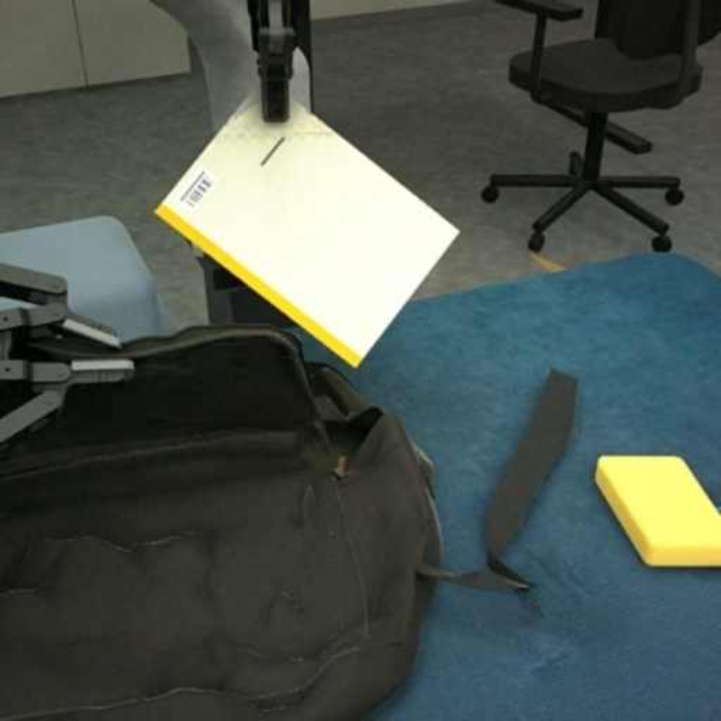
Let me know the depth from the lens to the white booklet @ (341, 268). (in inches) Approx. 31.6 in.
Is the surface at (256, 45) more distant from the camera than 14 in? Yes.
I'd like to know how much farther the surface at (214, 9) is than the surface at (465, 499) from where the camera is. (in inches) Approx. 6.0 in.
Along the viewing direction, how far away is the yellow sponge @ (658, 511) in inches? Approx. 29.5 in.
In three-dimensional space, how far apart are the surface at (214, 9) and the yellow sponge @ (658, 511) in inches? Approx. 24.9 in.
